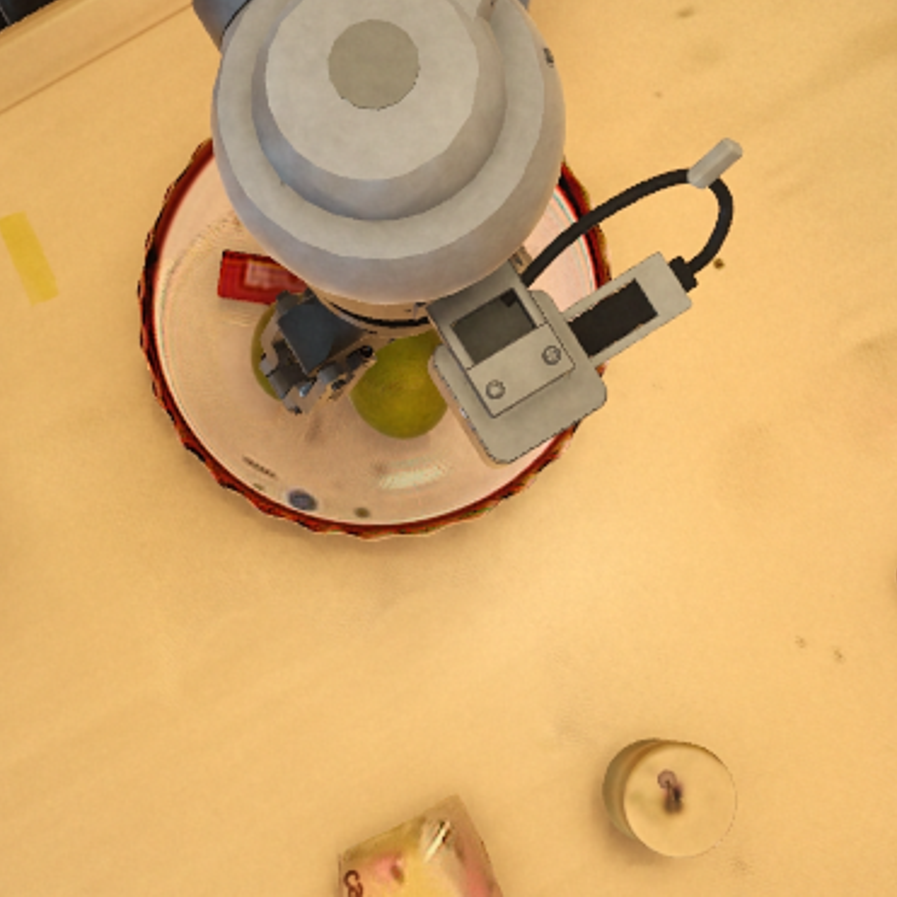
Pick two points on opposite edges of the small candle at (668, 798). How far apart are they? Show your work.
True size ~ 4.8 cm
Edge pixels: (652, 848), (687, 742)
Size in the image = sqrt((687 - 652)**2 + (848 - 742)**2) = 112 px
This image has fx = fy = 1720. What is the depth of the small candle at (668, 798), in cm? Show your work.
Distance from the camera = focal length * true size / size in the image = 1720 * 4.8 / 112 = 73.7 cm
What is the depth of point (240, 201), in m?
0.443
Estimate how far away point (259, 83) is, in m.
0.421
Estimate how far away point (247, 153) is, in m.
0.434
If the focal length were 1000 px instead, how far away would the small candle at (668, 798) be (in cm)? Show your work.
Distance from the camera = focal length * true size / size in the image = 1000 * 4.8 / 112 = 42.9 cm
